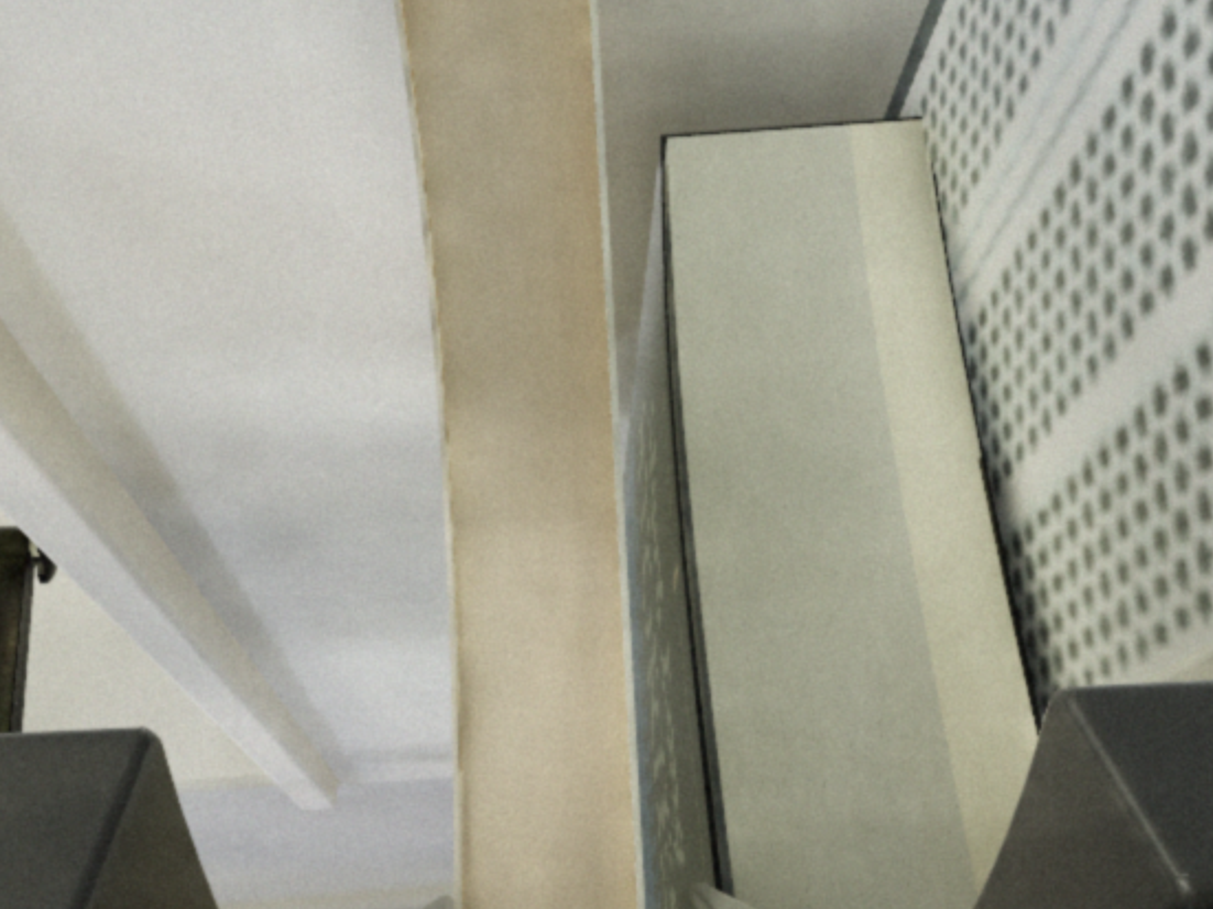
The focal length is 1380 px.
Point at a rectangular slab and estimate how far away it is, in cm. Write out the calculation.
Pixel: (531, 685)
Endpoints: (438, 427), (618, 415)
Apparent span = √((618 - 438)² + (427 - 415)²) = 180 px
Physical span ≈ 2.0 cm
Depth = focal length × physical span / apparent span = 1380 × 2.0 / 180 = 15.3 cm
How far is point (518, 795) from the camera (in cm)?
13.6
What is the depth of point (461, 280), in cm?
16.2
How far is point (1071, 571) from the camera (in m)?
0.176
